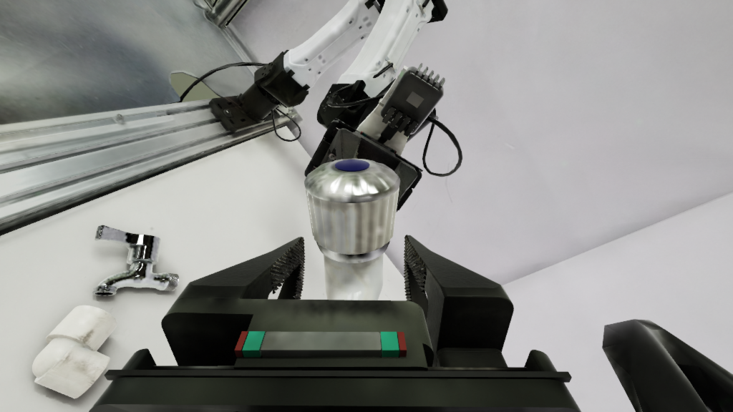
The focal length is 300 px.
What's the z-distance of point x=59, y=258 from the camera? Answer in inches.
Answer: 11.6 inches
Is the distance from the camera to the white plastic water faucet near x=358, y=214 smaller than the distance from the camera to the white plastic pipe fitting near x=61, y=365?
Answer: yes
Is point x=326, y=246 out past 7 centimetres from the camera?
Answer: yes
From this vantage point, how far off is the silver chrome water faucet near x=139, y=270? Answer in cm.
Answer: 32.6 centimetres
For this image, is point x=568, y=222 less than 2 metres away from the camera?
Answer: yes
